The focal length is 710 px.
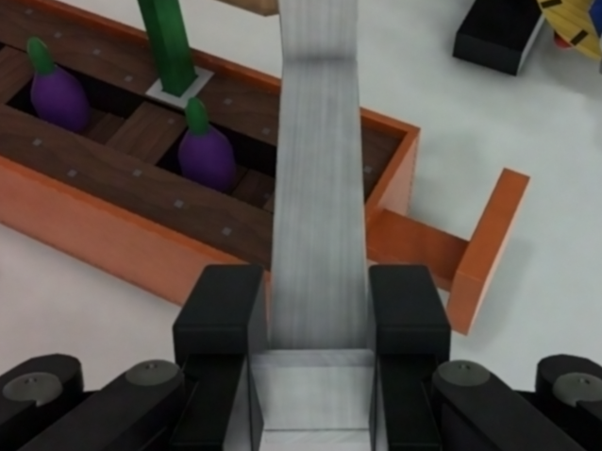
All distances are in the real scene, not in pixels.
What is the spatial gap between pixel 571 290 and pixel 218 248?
109mm

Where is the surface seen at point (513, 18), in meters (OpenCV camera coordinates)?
(0.081, -0.079, 0.267)

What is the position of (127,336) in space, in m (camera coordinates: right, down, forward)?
(-0.051, 0.033, 0.211)

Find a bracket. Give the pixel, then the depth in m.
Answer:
[318, 149], 0.118 m

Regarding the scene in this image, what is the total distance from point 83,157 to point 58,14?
0.065 m

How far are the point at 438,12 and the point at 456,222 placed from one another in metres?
0.106

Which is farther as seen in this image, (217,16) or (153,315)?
(217,16)

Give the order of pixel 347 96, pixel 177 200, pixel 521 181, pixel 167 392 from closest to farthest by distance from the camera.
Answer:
pixel 167 392 → pixel 347 96 → pixel 521 181 → pixel 177 200

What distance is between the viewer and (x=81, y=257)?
8.80 inches

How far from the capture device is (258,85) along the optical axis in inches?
8.55

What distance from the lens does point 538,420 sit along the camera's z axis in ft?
0.181

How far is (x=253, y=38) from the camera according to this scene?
28.6 cm

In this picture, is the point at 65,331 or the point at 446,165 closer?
the point at 65,331

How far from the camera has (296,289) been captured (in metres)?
0.102

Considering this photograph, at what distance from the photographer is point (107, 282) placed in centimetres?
22.3

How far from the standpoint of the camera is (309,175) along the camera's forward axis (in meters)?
0.115

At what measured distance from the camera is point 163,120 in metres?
0.214

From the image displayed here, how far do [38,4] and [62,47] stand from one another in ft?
0.074

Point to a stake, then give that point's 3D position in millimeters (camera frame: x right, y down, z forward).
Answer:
(170,43), at (-37, -51, 202)
